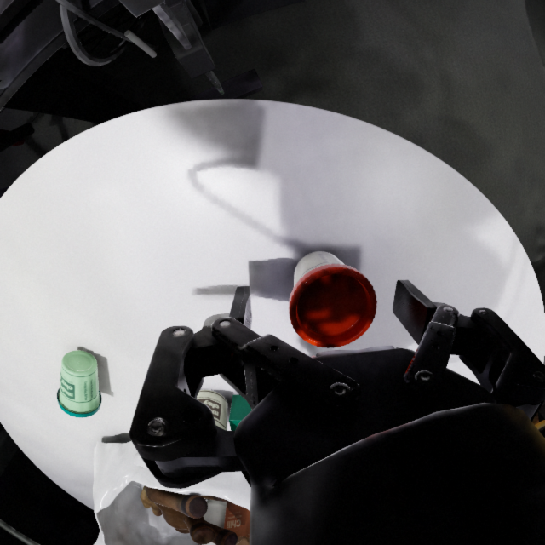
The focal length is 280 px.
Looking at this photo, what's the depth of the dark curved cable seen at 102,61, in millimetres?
118 mm.
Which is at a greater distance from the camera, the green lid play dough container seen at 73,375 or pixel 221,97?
Pixel 221,97.
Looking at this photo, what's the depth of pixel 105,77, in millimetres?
311 mm.
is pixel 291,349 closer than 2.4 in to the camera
No.
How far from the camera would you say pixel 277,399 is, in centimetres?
7.7 cm.
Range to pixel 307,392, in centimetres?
7.3 cm.
